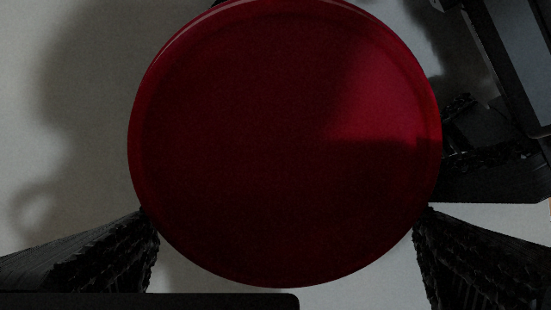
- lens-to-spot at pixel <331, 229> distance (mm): 166
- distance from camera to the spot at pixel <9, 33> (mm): 226
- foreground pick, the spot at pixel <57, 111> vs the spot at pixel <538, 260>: spot at pixel <538, 260>
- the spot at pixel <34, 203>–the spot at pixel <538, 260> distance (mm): 236
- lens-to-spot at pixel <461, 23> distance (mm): 226
